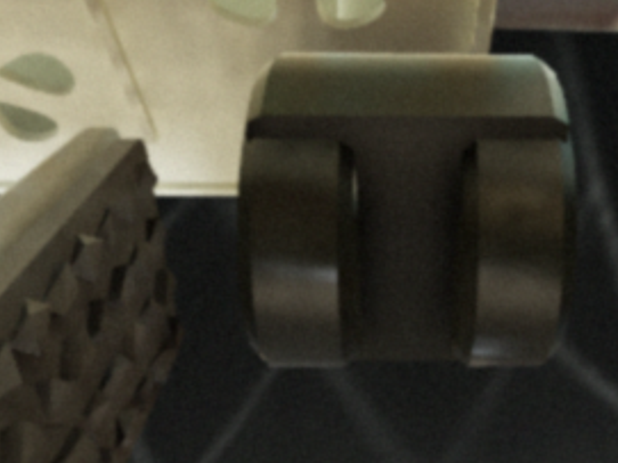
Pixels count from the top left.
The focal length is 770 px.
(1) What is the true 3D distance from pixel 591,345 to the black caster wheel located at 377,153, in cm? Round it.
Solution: 17 cm.
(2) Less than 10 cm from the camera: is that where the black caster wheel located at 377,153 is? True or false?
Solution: True.
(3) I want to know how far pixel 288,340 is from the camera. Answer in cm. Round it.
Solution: 7 cm.
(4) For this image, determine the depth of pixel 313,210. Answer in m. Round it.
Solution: 0.06 m.
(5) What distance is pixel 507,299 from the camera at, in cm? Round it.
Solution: 6 cm.
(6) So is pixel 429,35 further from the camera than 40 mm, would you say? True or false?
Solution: True.
